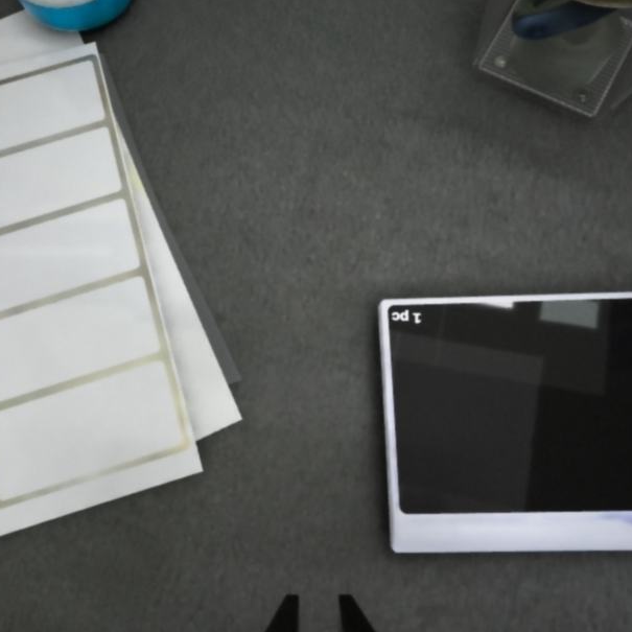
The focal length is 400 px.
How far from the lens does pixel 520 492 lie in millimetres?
178

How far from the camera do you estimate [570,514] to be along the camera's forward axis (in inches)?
6.90

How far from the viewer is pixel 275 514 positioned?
193 millimetres

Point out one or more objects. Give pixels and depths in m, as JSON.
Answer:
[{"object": "flat rectangular box", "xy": [538, 454], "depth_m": 0.182}, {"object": "clear case", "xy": [540, 31], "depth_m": 0.216}]

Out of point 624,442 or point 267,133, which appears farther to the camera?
point 267,133

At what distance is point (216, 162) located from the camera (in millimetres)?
250

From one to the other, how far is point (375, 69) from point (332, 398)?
20.8 cm

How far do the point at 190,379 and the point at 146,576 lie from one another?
9.9 centimetres

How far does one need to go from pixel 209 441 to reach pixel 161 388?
3.8 cm

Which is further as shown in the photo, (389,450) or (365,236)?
(365,236)

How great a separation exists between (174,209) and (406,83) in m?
0.16

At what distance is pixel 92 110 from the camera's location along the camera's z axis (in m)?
0.26

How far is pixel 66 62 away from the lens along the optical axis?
26.6 cm

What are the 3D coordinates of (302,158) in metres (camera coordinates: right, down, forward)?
(-0.009, -0.094, 0.249)

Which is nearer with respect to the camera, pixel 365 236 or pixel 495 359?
pixel 495 359

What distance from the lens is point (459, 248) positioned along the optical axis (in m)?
0.23

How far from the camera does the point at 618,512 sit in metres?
0.17

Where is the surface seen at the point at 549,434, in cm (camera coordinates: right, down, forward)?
(11.0, 5.6, 18.5)
